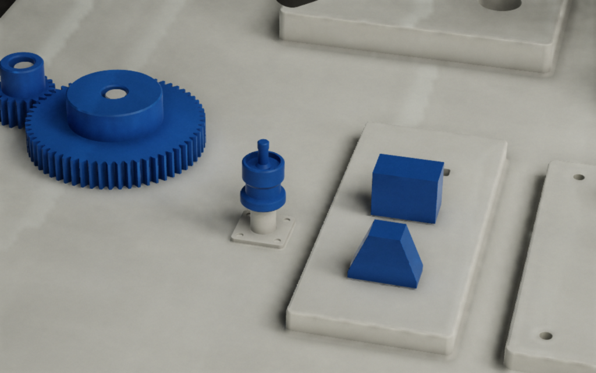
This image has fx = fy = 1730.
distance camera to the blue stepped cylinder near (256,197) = 21.5 in
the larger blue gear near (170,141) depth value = 23.1 in
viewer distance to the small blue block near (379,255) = 20.3 in
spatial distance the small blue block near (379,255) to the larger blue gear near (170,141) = 4.1 in
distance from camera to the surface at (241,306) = 20.6 in
